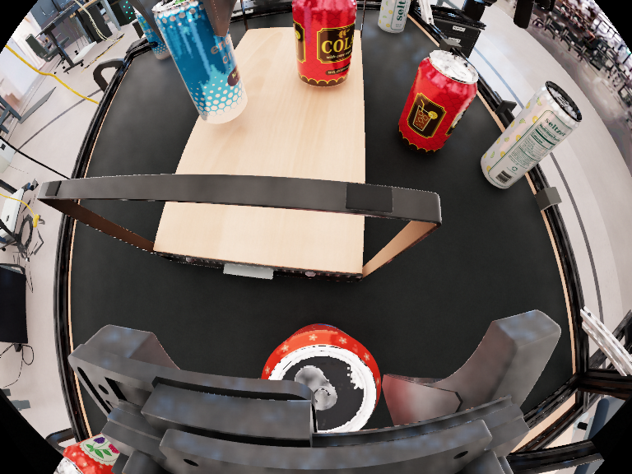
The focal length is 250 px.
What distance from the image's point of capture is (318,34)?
0.191 meters

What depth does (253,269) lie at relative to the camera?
0.212 metres

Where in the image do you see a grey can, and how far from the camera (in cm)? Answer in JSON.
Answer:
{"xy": [551, 124], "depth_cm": 15.1}

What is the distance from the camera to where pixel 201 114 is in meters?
0.213

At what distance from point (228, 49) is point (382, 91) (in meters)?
0.246

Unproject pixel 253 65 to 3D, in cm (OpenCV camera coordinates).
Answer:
(-8.7, -24.0, 28.8)

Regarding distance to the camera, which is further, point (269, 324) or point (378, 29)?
point (378, 29)

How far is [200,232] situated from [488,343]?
22.4 cm

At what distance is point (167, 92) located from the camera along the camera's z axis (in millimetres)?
338

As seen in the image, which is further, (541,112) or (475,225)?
(475,225)

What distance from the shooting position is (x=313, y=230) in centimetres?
21.3

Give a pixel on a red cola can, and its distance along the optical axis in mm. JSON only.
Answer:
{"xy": [326, 20], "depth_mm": 174}

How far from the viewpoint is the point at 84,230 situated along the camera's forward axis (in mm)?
261

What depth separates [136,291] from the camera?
0.237 m

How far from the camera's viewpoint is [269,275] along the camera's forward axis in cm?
21.0

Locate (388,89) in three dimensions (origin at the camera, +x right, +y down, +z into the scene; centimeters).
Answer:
(11.0, -22.5, 32.7)

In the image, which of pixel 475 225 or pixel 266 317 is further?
pixel 475 225

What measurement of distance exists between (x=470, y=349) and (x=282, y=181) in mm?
265

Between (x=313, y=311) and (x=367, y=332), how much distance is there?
5.7 cm

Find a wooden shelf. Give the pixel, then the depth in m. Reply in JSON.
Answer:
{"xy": [274, 157], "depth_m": 0.236}
